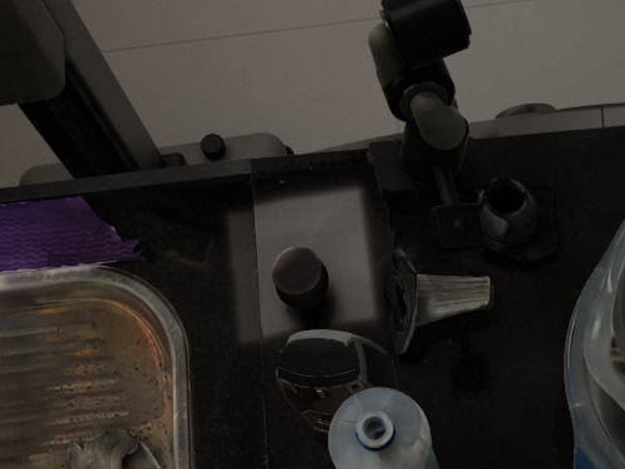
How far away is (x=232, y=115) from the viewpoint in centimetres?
255.6

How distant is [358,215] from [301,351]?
256mm

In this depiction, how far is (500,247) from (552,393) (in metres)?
0.16

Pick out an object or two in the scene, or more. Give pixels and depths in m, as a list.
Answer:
- purple wavy cloth [34, 238]: 1.460 m
- white pleated filter [453, 298]: 1.318 m

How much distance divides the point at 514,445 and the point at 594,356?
0.33m

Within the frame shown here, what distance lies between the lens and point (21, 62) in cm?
144.7

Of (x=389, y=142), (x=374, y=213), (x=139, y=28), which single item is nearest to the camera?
(x=389, y=142)

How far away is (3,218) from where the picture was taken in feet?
4.82

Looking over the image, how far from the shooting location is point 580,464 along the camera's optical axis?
115.6 cm

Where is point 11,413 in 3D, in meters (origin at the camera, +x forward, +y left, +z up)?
(1.547, 0.343, -0.205)

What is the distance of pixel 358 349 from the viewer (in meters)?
1.21

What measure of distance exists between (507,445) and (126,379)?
46.0cm

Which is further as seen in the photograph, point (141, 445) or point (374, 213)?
point (141, 445)

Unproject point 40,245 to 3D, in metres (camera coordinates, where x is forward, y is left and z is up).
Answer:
(1.458, 0.293, -0.012)

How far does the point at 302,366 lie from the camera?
120.4cm

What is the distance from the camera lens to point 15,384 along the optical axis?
1534 millimetres

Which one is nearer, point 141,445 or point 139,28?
point 141,445

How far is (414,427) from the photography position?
109.7 cm
